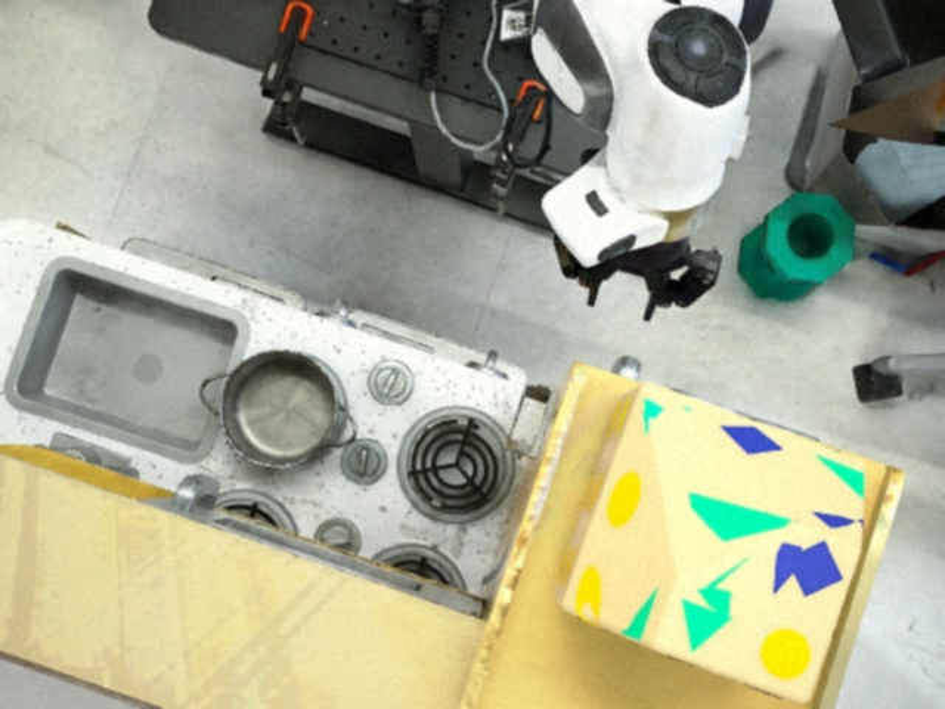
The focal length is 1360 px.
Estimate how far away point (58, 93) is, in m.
2.190
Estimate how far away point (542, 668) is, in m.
1.105
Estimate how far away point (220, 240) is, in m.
2.164
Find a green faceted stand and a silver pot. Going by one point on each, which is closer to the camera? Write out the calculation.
Green faceted stand: pixel (801, 256), depth ≈ 200.2 cm
Silver pot: pixel (290, 403), depth ≈ 155.0 cm
Comparison: 155.0 < 200.2
Answer: silver pot
